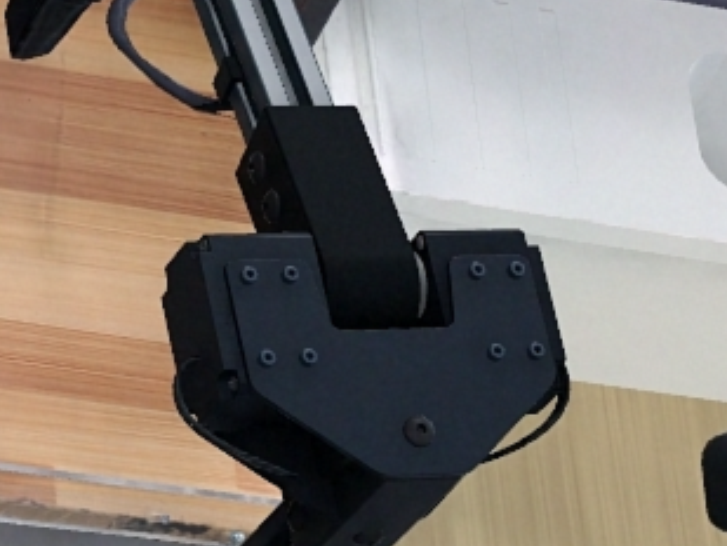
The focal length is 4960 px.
the point at column 438, row 485 distance from viewpoint (metres): 1.30
straight-line distance the point at column 144, row 325 to the point at column 363, row 394 (metres): 0.52
more distant: the point at column 29, row 285 or the point at column 302, row 52: point at column 29, row 285
the point at column 363, row 394 depth (from camera) (metres): 1.30
viewer distance to the point at column 83, row 76 (metres): 1.87
nearer item, the point at column 144, row 325 vs the point at column 707, row 488: point at column 707, row 488
